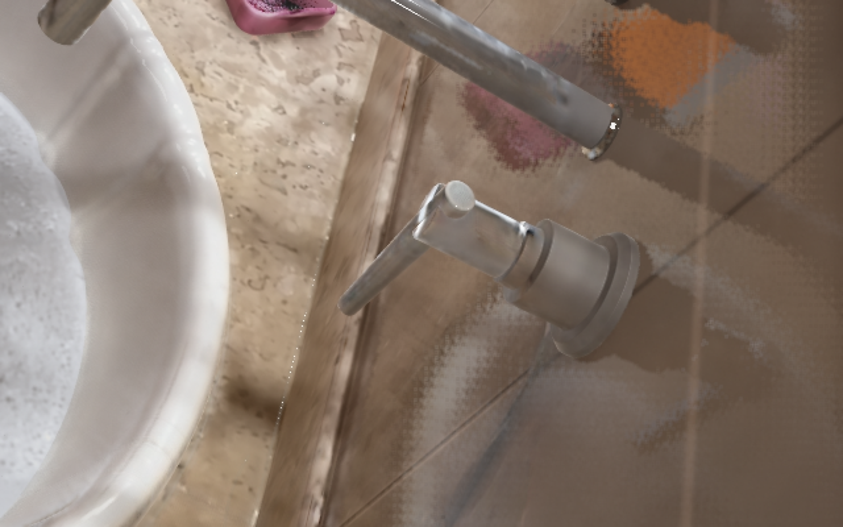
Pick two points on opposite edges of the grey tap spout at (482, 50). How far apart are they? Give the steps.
Real size ≈ 2.0 cm
Edges: (466, 78), (492, 36)
Size in the image = √((492 - 466)² + (78 - 36)²) = 49 px
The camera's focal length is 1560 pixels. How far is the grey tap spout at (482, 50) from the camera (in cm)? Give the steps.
Depth = focal length · real size / size in the image = 1560 · 2.0 / 49 = 63.7 cm
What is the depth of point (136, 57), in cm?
91.2
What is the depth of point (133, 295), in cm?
89.1
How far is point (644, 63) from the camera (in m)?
0.642
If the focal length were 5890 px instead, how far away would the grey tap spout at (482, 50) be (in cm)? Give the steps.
Depth = focal length · real size / size in the image = 5890 · 2.0 / 49 = 240.4 cm
